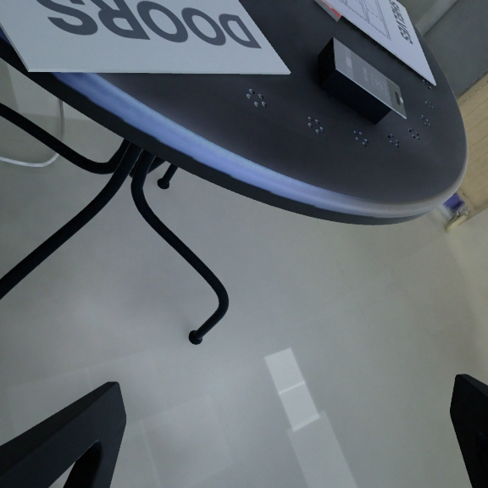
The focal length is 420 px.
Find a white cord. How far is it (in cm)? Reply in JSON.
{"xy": [51, 160], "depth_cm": 97.7}
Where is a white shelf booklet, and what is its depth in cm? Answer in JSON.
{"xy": [404, 40], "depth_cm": 57.8}
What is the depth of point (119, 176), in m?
0.697
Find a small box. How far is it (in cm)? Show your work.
Pixel: (374, 87)
Endpoints: (317, 55), (390, 110)
Size in the image = √((390 − 317)² + (110 − 55)²) = 91 px
Actual size ≈ 8.5 cm
Depth = focal length × actual size / size in the image = 420 × 8.5 / 91 = 39.2 cm
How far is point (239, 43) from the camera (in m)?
0.316
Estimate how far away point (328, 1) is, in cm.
47.1
